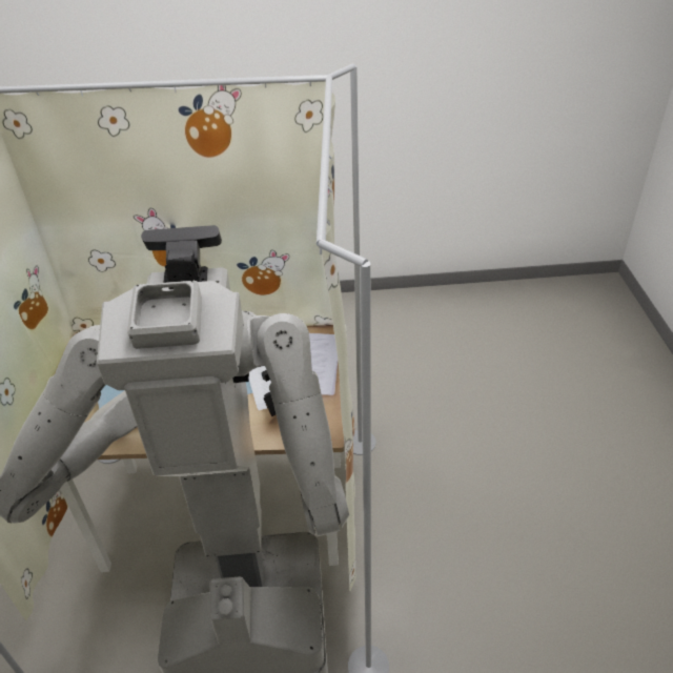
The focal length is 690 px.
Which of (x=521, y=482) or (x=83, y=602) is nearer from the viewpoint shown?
(x=83, y=602)

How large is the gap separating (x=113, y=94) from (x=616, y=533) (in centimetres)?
236.4

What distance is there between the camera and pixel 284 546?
7.898 ft

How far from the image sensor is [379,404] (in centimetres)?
323.5

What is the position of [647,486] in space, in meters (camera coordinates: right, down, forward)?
(1.278, 0.616, 2.836)

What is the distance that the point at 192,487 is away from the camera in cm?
181.6

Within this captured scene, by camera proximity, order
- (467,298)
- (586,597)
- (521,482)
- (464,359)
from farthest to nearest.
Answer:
(467,298)
(464,359)
(521,482)
(586,597)

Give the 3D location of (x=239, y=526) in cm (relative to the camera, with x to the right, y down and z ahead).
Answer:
(-27.5, 53.6, 194.7)

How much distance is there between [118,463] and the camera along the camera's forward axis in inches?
119.03

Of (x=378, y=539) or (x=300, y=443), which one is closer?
(x=300, y=443)

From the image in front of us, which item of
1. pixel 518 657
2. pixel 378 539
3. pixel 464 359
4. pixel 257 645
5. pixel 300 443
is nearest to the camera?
pixel 300 443

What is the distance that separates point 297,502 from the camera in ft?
9.309

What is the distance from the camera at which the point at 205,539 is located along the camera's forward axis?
197.7cm

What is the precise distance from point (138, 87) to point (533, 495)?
2.112 m

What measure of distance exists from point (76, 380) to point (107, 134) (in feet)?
2.777

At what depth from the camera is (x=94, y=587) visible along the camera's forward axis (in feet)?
8.469

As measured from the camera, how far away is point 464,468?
9.636 ft

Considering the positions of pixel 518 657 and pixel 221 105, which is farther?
pixel 518 657

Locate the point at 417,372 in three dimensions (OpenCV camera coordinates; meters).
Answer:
(0.400, 0.178, 3.385)

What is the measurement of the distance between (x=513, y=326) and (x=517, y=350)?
189 millimetres

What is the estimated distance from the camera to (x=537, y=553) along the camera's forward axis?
103.26 inches

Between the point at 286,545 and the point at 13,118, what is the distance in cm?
161.3

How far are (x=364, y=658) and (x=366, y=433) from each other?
3.898 feet
